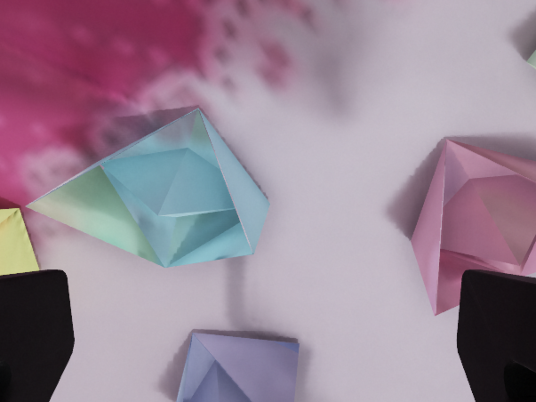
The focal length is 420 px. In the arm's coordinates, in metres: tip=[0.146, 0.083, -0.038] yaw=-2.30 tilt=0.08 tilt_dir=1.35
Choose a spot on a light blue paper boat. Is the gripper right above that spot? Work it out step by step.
Light blue paper boat: pixel (148, 205)
Going straight down, the gripper lands at: (292, 193)
Error right in the image ≈ -0.034 m
Error up in the image ≈ 0.003 m
Image right, in the arm's axes = (cos(yaw), sin(yaw)) = (cos(-2.30), sin(-2.30)) = (-0.666, -0.746)
Image up, in the arm's axes = (-sin(yaw), cos(yaw)) = (0.746, -0.666)
Move = error right * image right + error up * image up = -0.034 * (-0.666, -0.746) + 0.003 * (0.746, -0.666) = (0.025, 0.023) m
New position = tip + move = (0.146, 0.083) + (0.025, 0.023) = (0.171, 0.106) m
Distance to move = sqrt(0.025^2 + 0.023^2) = 0.034 m
Lined up (within 0.02 m)? 0.034 >= 0.02, so no
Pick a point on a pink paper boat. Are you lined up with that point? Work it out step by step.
Pink paper boat: pixel (482, 195)
Going straight down, the gripper lands at: (292, 193)
Error right in the image ≈ 0.054 m
Error up in the image ≈ 0.003 m
Image right, in the arm's axes = (cos(yaw), sin(yaw)) = (cos(-2.30), sin(-2.30)) = (-0.666, -0.746)
Image up, in the arm's axes = (-sin(yaw), cos(yaw)) = (0.746, -0.666)
Move = error right * image right + error up * image up = 0.054 * (-0.666, -0.746) + 0.003 * (0.746, -0.666) = (-0.034, -0.042) m
New position = tip + move = (0.146, 0.083) + (-0.034, -0.042) = (0.112, 0.041) m
Distance to move = sqrt((-0.034)^2 + (-0.042)^2) = 0.054 m
Lined up (within 0.02 m)? 0.054 >= 0.02, so no
